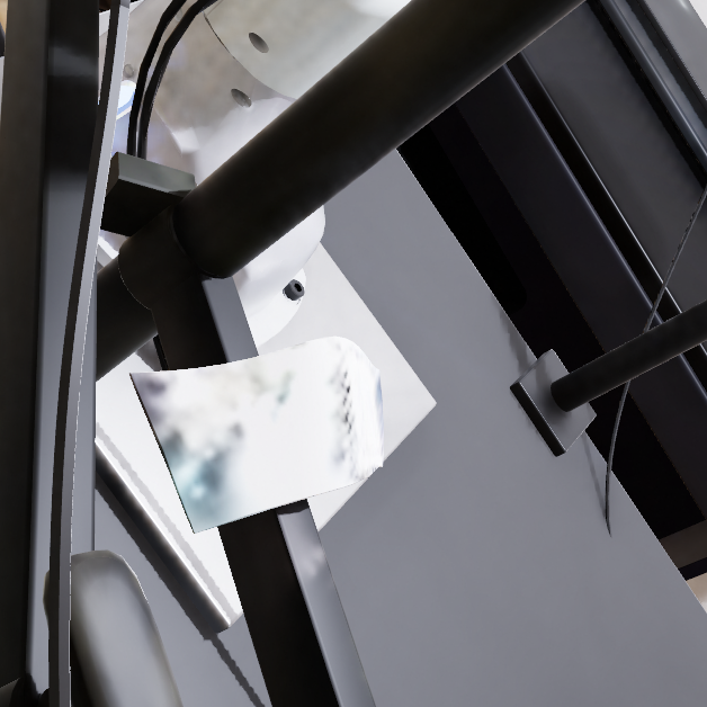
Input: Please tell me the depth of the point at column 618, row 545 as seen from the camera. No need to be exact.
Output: Around 113 centimeters
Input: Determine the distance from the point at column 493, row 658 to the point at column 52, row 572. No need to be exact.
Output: Around 77 centimeters
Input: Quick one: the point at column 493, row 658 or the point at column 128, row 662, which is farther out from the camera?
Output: The point at column 493, row 658
